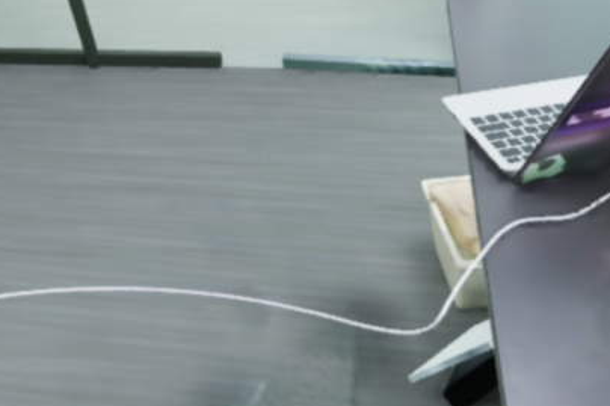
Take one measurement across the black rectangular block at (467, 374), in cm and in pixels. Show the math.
Actual span ≈ 13.4 cm
Edges: (446, 347), (484, 396)
Apparent span = √((484 - 446)² + (396 - 347)²) = 62 px
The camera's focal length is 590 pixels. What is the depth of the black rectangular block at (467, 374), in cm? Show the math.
Depth = focal length · actual span / apparent span = 590 · 13.4 / 62 = 127.5 cm
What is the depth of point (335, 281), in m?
1.59
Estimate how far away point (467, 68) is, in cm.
86.0
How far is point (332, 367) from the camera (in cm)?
138.8
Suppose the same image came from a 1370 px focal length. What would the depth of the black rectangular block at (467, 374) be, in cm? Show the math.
Depth = focal length · actual span / apparent span = 1370 · 13.4 / 62 = 296.1 cm
